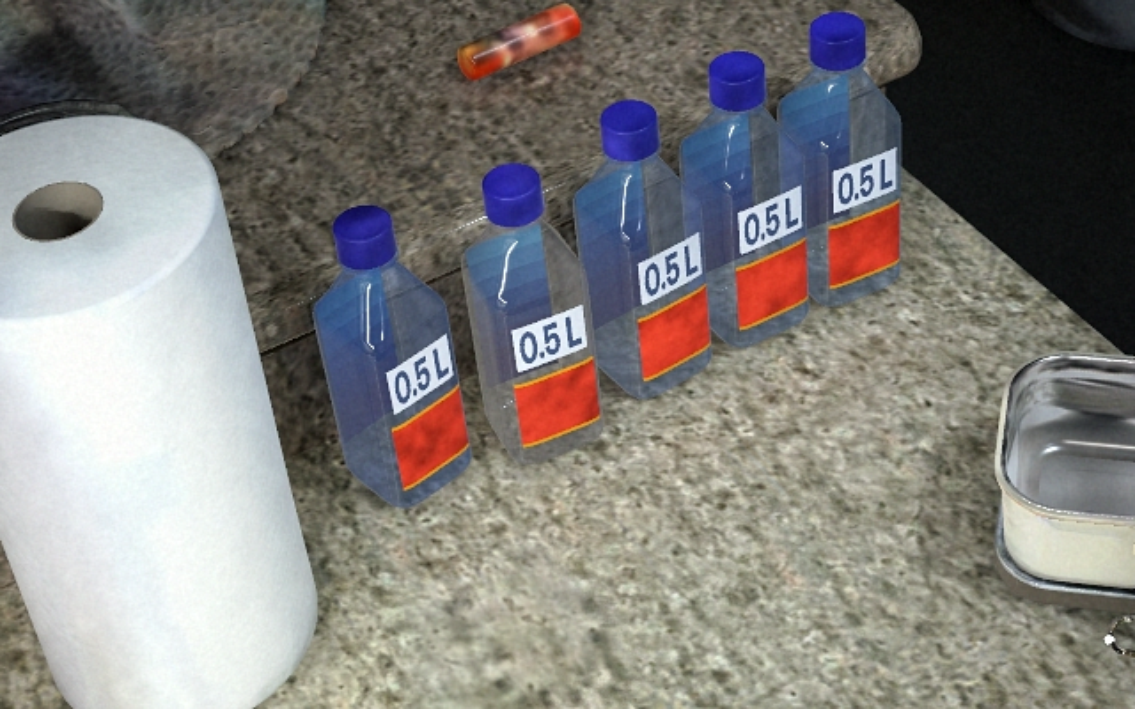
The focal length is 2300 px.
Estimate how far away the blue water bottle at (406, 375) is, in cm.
126.6
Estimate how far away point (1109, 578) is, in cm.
115.3
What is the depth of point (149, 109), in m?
1.357
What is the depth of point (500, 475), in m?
1.279
